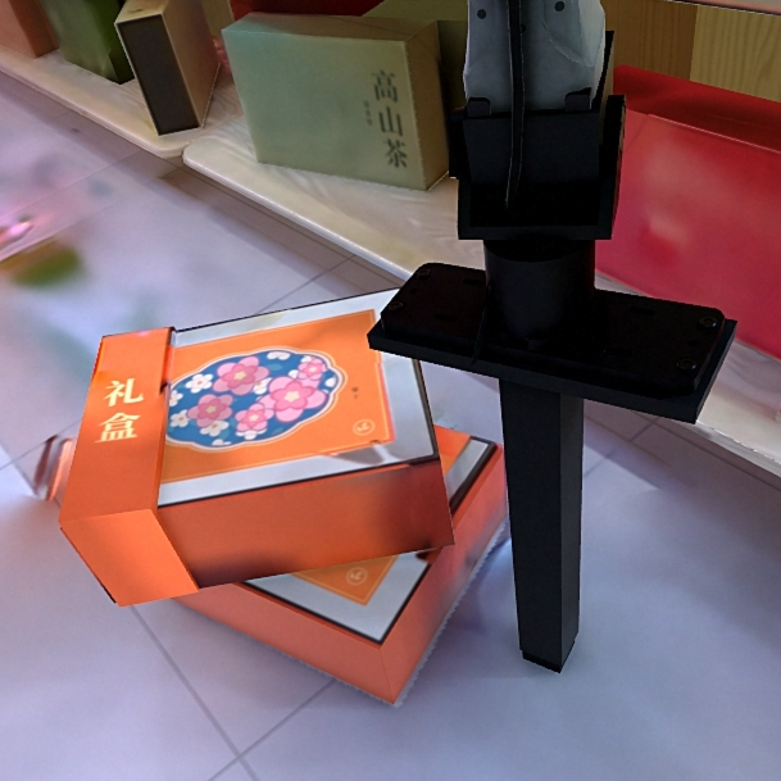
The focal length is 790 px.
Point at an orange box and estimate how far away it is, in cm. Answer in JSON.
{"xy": [189, 440], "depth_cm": 74.1}
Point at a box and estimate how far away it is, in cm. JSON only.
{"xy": [172, 100], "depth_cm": 148.8}
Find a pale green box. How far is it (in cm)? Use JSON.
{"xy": [386, 104], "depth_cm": 112.1}
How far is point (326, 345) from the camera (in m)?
0.80
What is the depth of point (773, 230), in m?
0.73
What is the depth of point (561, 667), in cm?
75.0
